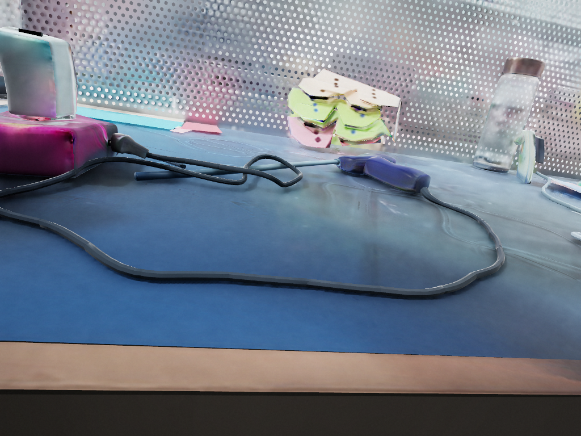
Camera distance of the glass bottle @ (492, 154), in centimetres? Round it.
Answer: ~68 centimetres
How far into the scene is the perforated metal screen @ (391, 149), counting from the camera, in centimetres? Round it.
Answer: ~72 centimetres
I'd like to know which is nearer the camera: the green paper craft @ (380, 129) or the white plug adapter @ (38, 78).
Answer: The white plug adapter
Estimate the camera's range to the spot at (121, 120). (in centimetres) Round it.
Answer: ~53 centimetres
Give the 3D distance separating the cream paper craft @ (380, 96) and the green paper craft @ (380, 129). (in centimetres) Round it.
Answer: ~5 centimetres
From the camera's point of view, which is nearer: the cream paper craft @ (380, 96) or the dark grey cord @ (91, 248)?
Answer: The dark grey cord
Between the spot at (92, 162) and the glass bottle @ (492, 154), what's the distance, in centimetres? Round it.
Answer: ~65 centimetres
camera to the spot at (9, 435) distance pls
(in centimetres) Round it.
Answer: ~11 centimetres
